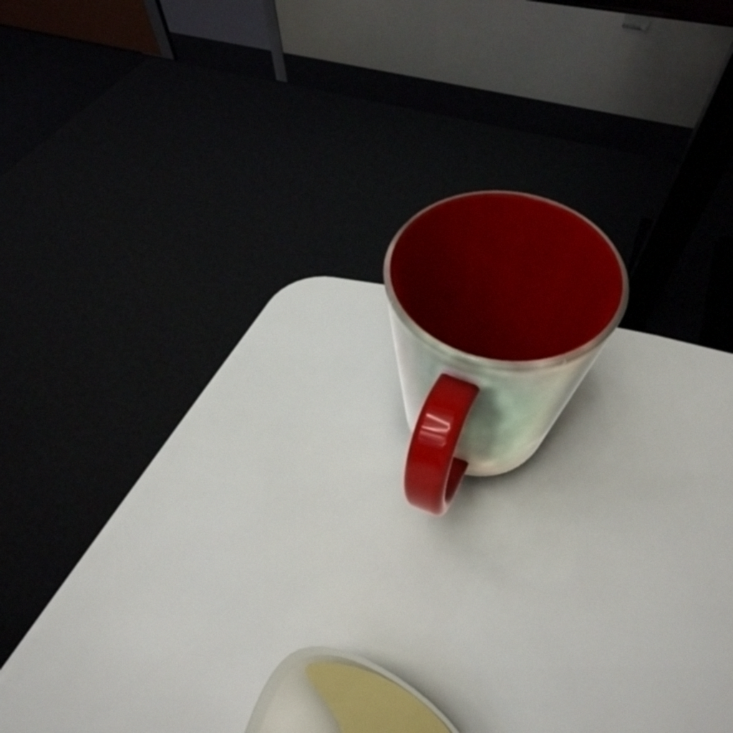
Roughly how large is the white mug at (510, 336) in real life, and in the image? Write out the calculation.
True size ≈ 12.2 cm
Edge pixels: (497, 190), (523, 462)
Apparent size = √((523 − 497)² + (462 − 190)²) = 273 px
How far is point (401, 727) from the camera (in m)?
0.213
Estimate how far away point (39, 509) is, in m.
1.065
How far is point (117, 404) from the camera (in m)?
1.188
